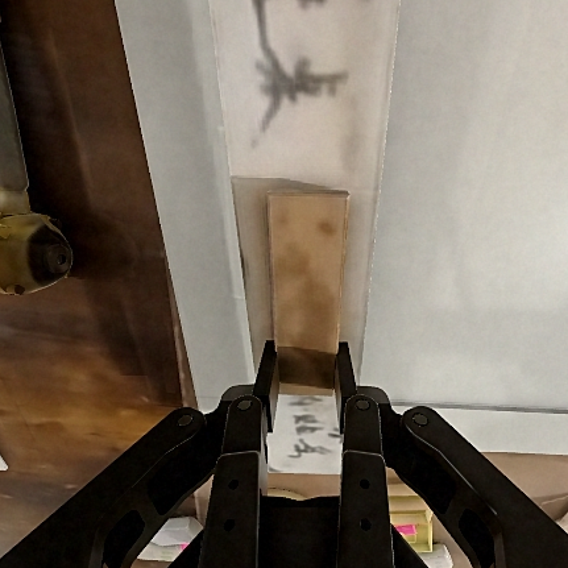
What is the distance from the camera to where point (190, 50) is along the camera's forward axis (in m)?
0.147

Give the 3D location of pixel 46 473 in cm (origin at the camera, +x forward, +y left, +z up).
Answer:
(35.6, 27.9, -23.5)

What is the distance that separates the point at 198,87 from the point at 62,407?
0.326 m

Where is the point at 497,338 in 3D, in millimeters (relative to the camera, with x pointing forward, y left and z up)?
(183, -157, -41)

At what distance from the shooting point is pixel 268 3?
0.096 meters

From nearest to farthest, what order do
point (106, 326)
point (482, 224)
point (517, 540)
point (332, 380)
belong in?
point (517, 540) < point (332, 380) < point (482, 224) < point (106, 326)

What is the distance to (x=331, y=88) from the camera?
101mm

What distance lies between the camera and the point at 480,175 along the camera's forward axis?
0.150 metres

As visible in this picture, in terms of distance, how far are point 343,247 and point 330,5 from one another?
72 mm

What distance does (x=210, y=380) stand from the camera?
224mm

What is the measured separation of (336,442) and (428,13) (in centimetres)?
22.8

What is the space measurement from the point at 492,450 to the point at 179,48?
35.4 cm

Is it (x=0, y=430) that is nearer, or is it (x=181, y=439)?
(x=181, y=439)

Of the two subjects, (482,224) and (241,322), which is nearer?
(482,224)

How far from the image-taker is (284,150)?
11.0 centimetres

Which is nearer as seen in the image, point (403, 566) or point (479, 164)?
point (403, 566)

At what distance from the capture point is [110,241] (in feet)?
0.744

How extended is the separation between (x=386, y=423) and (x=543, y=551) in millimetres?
47

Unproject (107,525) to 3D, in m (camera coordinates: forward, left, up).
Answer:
(0.071, 0.043, -0.062)

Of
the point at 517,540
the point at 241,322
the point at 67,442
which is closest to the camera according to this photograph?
the point at 517,540

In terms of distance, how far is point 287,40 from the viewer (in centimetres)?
9.8

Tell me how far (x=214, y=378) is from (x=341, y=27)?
0.214 metres

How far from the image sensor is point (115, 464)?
8.2cm
